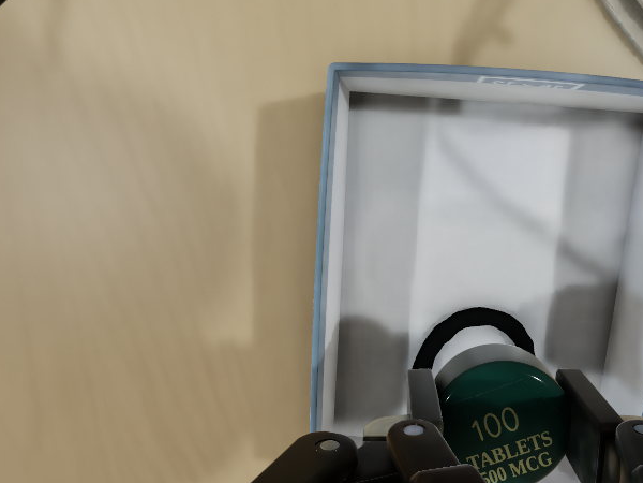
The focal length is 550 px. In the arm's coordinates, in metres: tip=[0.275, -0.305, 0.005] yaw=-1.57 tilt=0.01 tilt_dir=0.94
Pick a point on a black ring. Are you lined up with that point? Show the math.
Black ring: pixel (514, 326)
Spot straight below the gripper: (463, 328)
Error right in the picture: about 0.022 m
Error up in the picture: about 0.002 m
Picture right, in the arm's axes = (cos(yaw), sin(yaw)) = (cos(-1.57), sin(-1.57)) = (0.001, -1.000)
Picture up, in the arm's axes = (-sin(yaw), cos(yaw)) = (1.000, 0.001)
Move = error right * picture right + error up * picture up = 0.022 * (0.001, -1.000) + 0.002 * (1.000, 0.001) = (0.002, -0.022) m
Goal = tip + move = (0.275, -0.305) + (0.002, -0.022) = (0.277, -0.327) m
Distance to move = sqrt(0.002^2 + (-0.022)^2) = 0.022 m
Lined up (within 0.02 m)? 0.022 >= 0.02, so no
